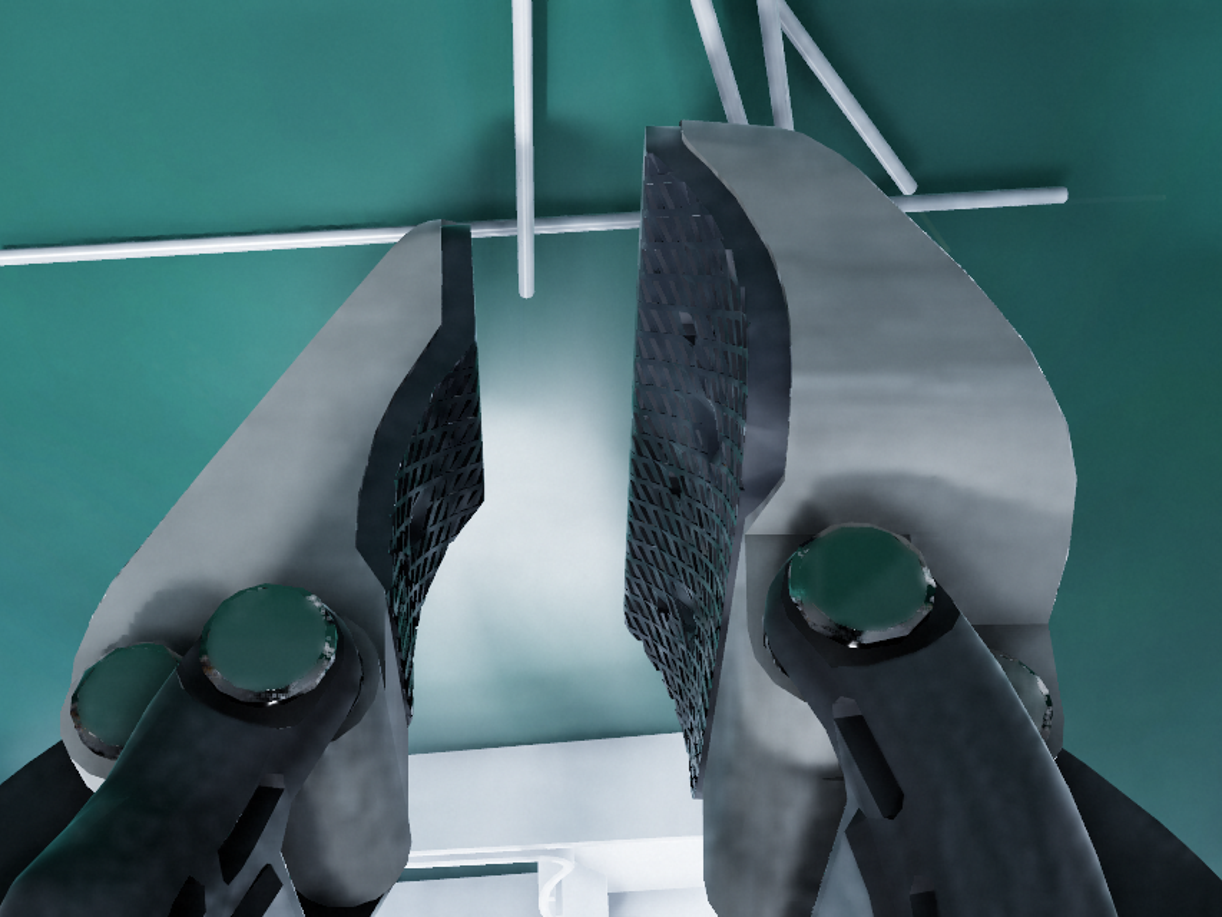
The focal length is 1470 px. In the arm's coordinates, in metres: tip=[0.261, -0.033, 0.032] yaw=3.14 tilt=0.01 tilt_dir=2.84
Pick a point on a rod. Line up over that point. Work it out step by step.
Rod: pixel (523, 43)
Going straight down, the gripper lands at: (552, 144)
Gap right in the picture ≈ -0.002 m
Gap up in the picture ≈ 0.015 m
Picture right, in the arm's axes = (cos(yaw), sin(yaw)) = (cos(3.14), sin(3.14)) = (-1.000, 0.002)
Picture up, in the arm's axes = (-sin(yaw), cos(yaw)) = (-0.002, -1.000)
Move = gap right * picture right + gap up * picture up = -0.002 * (-1.000, 0.002) + 0.015 * (-0.002, -1.000) = (0.002, -0.015) m
Goal = tip + move = (0.261, -0.033) + (0.002, -0.015) = (0.263, -0.048) m
Length of the move = sqrt(0.002^2 + (-0.015)^2) = 0.015 m
Already lined up (within 0.02 m)? 0.015 < 0.02, so yes
